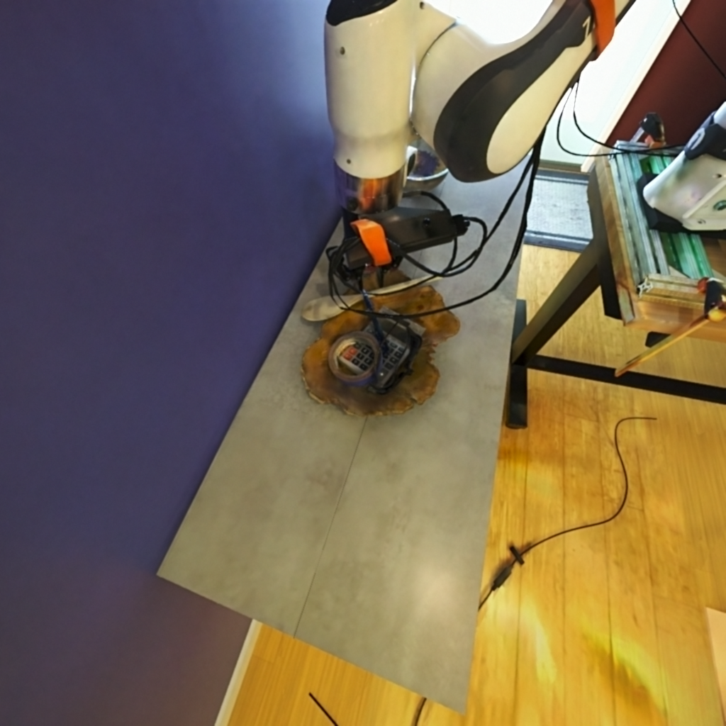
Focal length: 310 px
closest to lens, the spot at x=236, y=682 or the spot at x=236, y=418: spot at x=236, y=418
the spot at x=219, y=211 vs the blue tape roll seen at x=333, y=366 closest: spot at x=219, y=211
the spot at x=4, y=632 depth (centimetres): 26
est. distance the blue tape roll seen at x=333, y=366 to the spot at x=236, y=682 (centimetres): 103
sensor-to-spot at x=690, y=227 distance (centimetres): 61
